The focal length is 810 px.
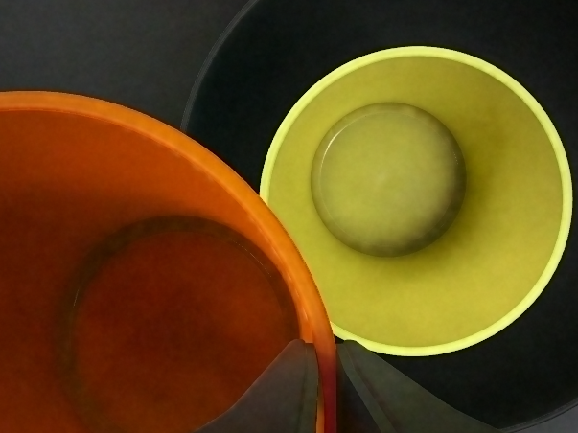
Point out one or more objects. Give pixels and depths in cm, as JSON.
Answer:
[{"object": "yellow cup", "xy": [425, 154], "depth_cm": 28.1}]

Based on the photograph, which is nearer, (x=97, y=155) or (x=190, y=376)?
(x=97, y=155)

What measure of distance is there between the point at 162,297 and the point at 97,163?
0.057 metres

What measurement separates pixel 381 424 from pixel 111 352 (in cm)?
13.0

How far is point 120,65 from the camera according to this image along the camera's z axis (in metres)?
0.350

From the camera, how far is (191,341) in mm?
177

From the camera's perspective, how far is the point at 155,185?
142 millimetres

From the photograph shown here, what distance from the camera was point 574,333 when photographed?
0.950ft

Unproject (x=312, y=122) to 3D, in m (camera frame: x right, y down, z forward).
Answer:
(0.007, -0.027, 0.232)

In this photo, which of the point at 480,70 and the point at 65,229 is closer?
the point at 65,229

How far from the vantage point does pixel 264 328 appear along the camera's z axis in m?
0.176

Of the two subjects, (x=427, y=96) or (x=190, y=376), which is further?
(x=427, y=96)

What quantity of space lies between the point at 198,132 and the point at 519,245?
0.120 metres

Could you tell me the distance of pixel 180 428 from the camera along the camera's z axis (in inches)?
6.96

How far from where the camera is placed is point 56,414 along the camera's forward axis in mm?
170

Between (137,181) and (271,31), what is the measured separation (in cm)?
16.8

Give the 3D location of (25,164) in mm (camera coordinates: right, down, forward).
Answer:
(-40, -8, 122)

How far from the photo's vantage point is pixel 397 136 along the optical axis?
0.281 m
